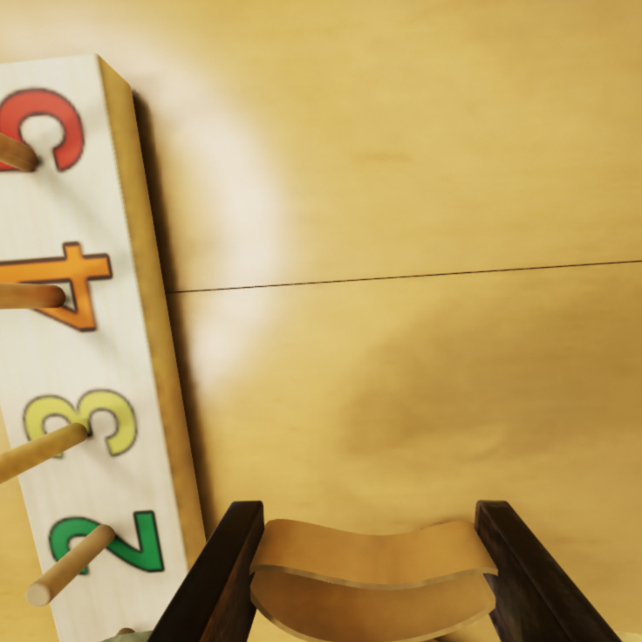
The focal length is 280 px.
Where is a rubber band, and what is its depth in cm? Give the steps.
Position in the image: (435, 602)
Endpoints: (251, 583), (489, 585)
Apparent span = √((489 − 251)² + (585 − 583)²) = 238 px
Real span ≈ 5.2 cm
Distance from the camera = focal length × real span / apparent span = 280 × 5.2 / 238 = 6.1 cm
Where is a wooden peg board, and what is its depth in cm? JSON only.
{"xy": [111, 526], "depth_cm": 9.8}
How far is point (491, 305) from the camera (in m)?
0.100
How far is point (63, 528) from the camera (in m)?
0.098
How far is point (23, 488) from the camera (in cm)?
9.7
